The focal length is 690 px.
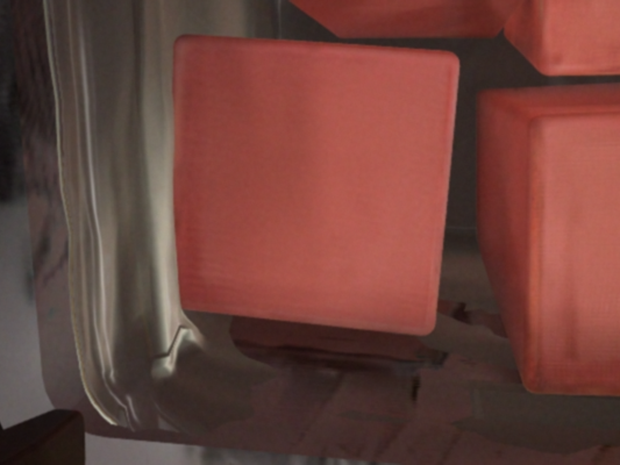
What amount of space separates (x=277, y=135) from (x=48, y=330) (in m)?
0.087

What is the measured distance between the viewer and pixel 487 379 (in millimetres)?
227

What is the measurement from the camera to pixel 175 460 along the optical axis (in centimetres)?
18.8

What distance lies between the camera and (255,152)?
0.706 feet

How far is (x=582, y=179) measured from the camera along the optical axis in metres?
0.199

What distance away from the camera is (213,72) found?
213mm

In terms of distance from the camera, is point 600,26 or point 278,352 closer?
point 600,26

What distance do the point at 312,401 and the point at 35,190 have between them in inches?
3.93

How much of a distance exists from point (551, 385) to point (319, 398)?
7.3 centimetres

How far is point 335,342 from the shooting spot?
25.6 cm

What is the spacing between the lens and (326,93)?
0.209 m

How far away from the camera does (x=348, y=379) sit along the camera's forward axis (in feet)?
0.740

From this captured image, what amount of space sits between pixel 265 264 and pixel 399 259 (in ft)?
0.140

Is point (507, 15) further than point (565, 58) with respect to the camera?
Yes

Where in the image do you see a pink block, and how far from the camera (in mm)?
[261, 176], 216 mm

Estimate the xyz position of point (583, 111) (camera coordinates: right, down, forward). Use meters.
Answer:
(0.081, -0.036, 0.203)

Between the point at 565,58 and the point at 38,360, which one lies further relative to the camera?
the point at 565,58

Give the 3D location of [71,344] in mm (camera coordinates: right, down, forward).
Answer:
(-70, 33, 203)
